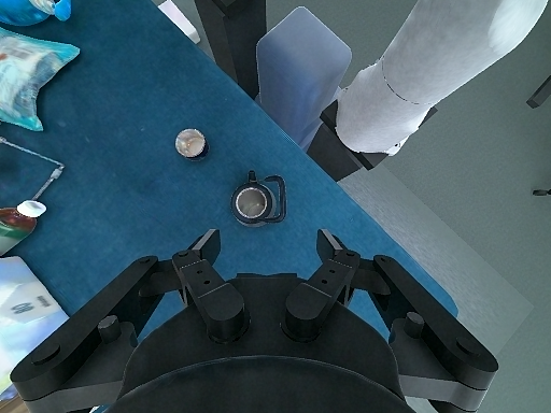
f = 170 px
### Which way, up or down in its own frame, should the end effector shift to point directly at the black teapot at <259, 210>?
down

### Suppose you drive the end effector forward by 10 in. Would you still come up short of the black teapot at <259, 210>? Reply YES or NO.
NO

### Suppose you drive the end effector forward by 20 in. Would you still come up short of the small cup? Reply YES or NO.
NO

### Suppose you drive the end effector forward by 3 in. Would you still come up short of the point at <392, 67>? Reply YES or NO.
YES

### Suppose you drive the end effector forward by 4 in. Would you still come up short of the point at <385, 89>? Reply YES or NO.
YES

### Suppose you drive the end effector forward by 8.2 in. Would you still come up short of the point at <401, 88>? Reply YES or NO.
NO

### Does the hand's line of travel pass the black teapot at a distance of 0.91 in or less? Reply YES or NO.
NO

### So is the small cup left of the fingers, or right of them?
left

